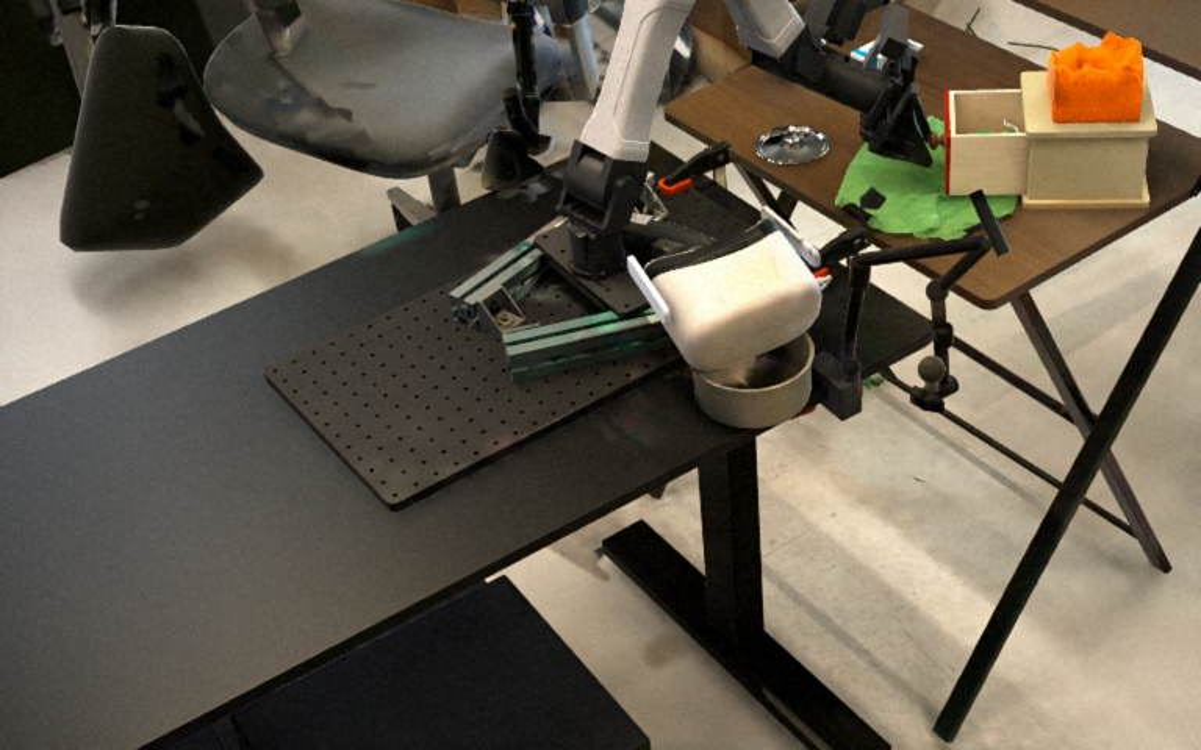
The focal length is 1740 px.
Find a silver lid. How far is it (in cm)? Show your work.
Pixel: (796, 152)
Edges: (755, 145), (830, 145)
Size in pixels = 830 - 755 = 75 px
True size ≈ 9.9 cm
Depth = focal length * true size / size in pixels = 1740 * 9.9 / 75 = 229.7 cm
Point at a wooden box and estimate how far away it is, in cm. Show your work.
Pixel: (1075, 172)
Edges: (928, 139), (1149, 139)
Size in pixels = 1149 - 928 = 221 px
True size ≈ 26.5 cm
Depth = focal length * true size / size in pixels = 1740 * 26.5 / 221 = 208.6 cm
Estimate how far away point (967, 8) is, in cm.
401.8
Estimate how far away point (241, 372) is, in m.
2.021
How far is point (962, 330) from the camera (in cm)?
310.5
